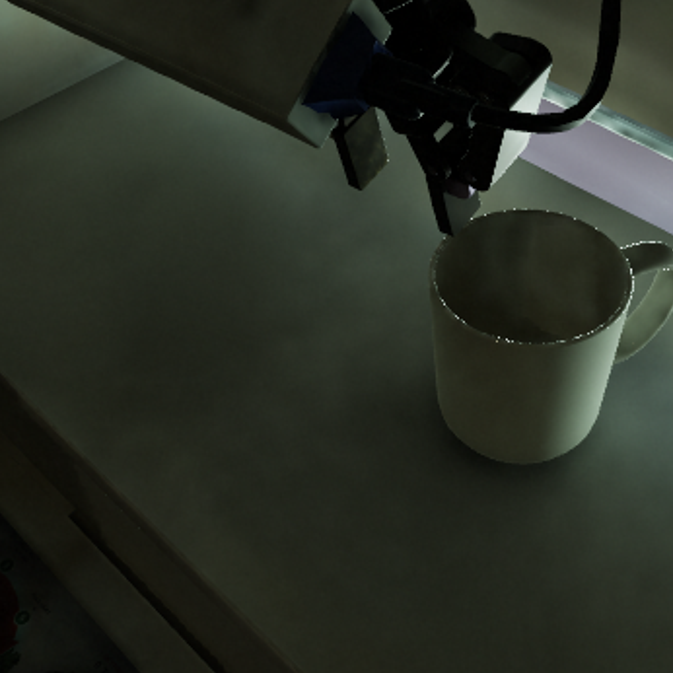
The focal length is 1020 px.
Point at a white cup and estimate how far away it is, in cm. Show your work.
Location: (565, 329)
Endpoints: (503, 460), (572, 218)
Size in pixels = sqrt((572 - 503)**2 + (460 - 218)**2) = 252 px
Real size ~ 12.1 cm
Depth = focal length * real size / size in pixels = 1020 * 12.1 / 252 = 49.0 cm
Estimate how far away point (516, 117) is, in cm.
23.7
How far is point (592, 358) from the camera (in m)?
0.443
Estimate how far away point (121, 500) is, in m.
0.511
